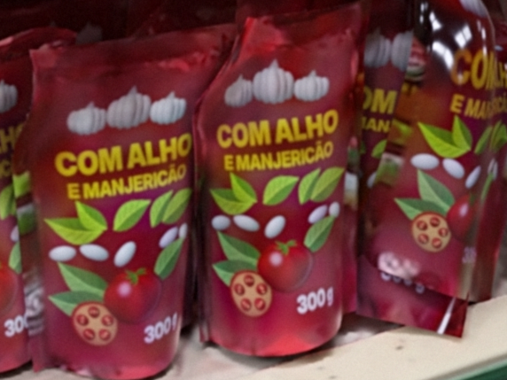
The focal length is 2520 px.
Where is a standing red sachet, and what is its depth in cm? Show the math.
Pixel: (261, 98)
Endpoints: (267, 355), (284, 14)
Span in the image = sqrt((284 - 267)**2 + (355 - 14)**2) = 341 px
Actual span ~ 17.6 cm
Depth = focal length * actual span / span in the image = 2520 * 17.6 / 341 = 130.1 cm
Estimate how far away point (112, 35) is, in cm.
131.3
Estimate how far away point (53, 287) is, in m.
1.268
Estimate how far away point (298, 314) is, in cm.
128.1
